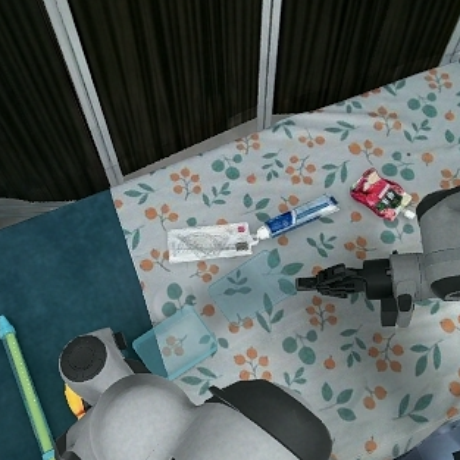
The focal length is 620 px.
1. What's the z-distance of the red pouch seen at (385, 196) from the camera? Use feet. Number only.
4.4
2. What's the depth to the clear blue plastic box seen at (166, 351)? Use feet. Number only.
4.1
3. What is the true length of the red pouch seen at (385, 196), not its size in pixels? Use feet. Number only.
0.4
